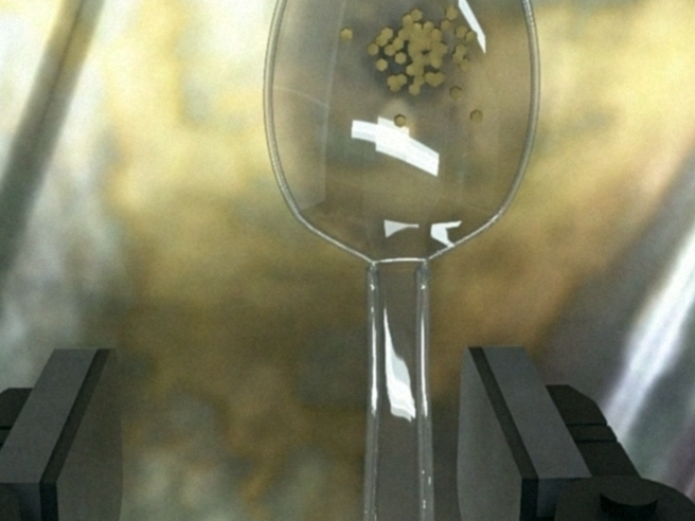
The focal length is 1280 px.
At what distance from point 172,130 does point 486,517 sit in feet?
0.202

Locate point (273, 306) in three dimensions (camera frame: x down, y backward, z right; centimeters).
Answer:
(0.6, -16.7, -1.0)

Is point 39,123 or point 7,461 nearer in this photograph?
point 7,461

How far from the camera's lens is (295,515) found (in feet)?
0.579

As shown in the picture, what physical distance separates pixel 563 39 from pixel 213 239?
5.1cm

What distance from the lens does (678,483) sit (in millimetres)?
177

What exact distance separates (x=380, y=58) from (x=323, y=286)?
0.031 metres

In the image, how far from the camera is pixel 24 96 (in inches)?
6.17

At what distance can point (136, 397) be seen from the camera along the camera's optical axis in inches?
6.70

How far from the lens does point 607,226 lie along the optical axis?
0.545 ft

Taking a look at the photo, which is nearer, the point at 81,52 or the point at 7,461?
the point at 7,461

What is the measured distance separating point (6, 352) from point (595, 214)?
0.079m

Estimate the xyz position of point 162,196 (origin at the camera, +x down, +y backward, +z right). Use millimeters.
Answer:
(-8, -162, -23)

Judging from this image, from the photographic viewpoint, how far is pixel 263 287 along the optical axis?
0.166 meters

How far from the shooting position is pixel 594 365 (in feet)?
0.565

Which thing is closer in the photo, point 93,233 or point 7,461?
point 7,461

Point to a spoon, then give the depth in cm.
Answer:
(442, 159), 16.1 cm

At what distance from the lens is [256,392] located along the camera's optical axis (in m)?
0.170
